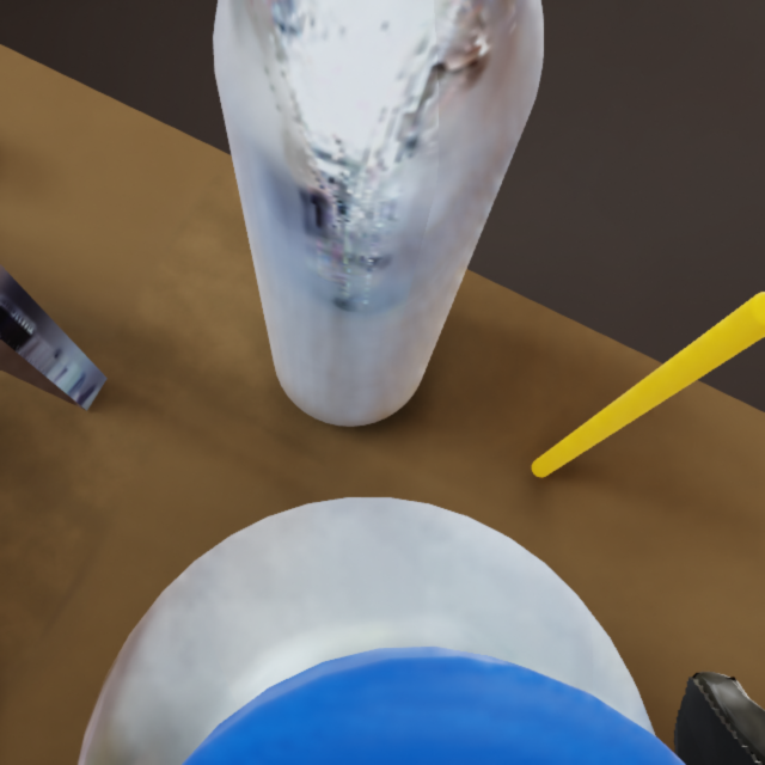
Compared with the jaws, is the thin yellow rod at column 707, row 347 on the left or the right? Use a full sentence.
Answer: To reach the thin yellow rod at column 707, row 347, the hand has to go right.
State whether the surface at column 219, row 11 appears left or right of the gripper. Use a full sentence.
Answer: Relative to the gripper, the surface at column 219, row 11 is on the left.
Which way is the surface at column 491, row 0, left or right of the gripper jaws? Use a full sentence.
Answer: Relative to the gripper, the surface at column 491, row 0 is on the right.
Could you tell me how far to the left or right the bottle at column 312, row 87 is from the fingers? Use a full sentence.
Answer: The lateral offset of the bottle at column 312, row 87 from the gripper fingertips is 0.1cm left.
